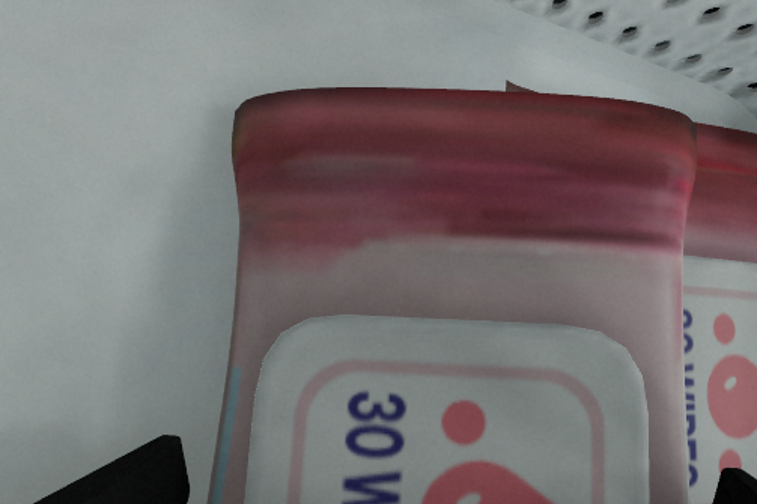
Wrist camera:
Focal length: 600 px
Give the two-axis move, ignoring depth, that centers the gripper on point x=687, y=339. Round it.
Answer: right: 5 centimeters / up: 0 centimeters
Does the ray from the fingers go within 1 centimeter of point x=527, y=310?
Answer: no
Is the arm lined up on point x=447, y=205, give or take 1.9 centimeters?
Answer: no
